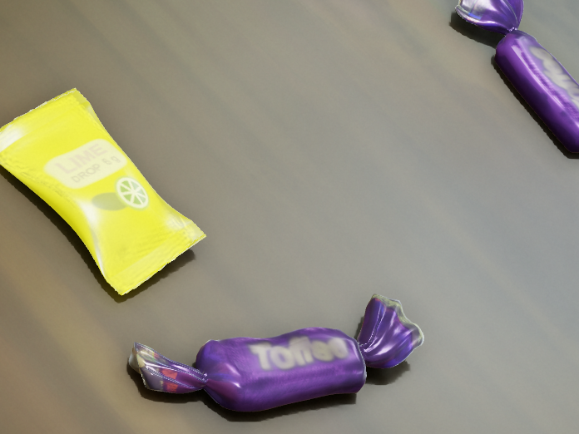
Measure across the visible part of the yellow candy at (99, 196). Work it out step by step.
Real size ≈ 6.0 cm
Endpoints: (26, 113), (162, 268)
Apparent size = √((162 - 26)² + (268 - 113)²) = 206 px
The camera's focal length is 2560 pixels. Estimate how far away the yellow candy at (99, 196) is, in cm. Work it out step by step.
Distance from the camera = focal length · real size / apparent size = 2560 · 6.0 / 206 = 74.6 cm
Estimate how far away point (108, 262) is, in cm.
70.3
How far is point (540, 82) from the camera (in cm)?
85.0
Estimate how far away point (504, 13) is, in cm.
86.5
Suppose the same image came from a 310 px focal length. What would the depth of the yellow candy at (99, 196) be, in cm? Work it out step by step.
Distance from the camera = focal length · real size / apparent size = 310 · 6.0 / 206 = 9.0 cm
